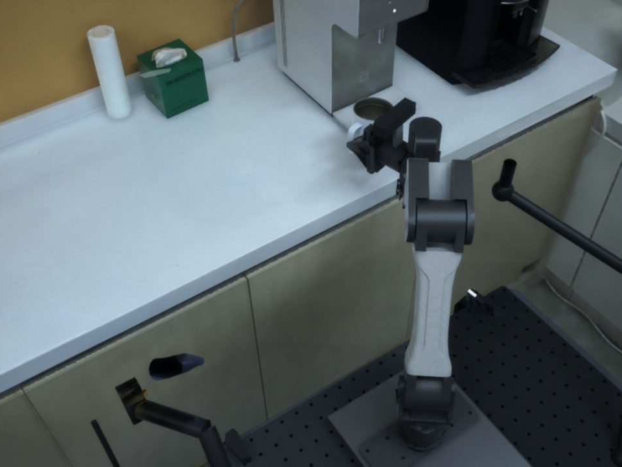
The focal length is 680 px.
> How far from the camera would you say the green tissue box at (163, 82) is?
Roughly 153cm
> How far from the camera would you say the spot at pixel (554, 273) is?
Roughly 222cm
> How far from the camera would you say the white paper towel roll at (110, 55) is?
Roughly 148cm
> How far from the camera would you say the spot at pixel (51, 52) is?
Roughly 149cm
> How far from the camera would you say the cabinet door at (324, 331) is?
Roughly 170cm
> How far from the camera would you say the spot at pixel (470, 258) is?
Roughly 191cm
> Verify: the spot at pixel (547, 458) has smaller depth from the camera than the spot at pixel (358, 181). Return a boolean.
True
